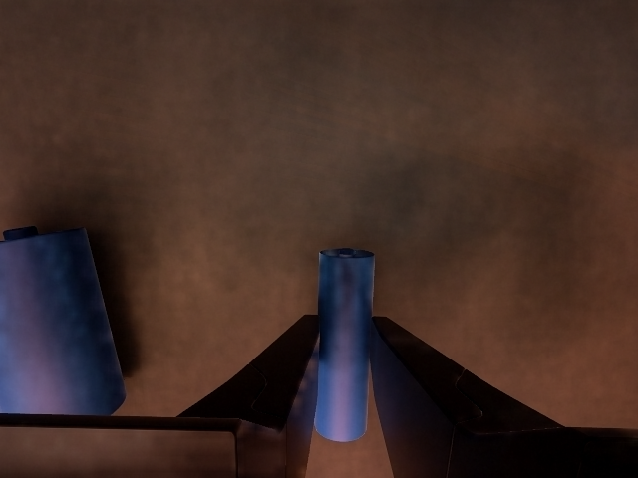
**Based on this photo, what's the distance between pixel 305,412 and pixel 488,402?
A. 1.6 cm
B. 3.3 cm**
B. 3.3 cm

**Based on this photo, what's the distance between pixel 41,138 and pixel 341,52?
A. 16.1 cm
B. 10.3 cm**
B. 10.3 cm

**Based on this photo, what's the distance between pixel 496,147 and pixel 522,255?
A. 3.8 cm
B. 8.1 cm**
A. 3.8 cm

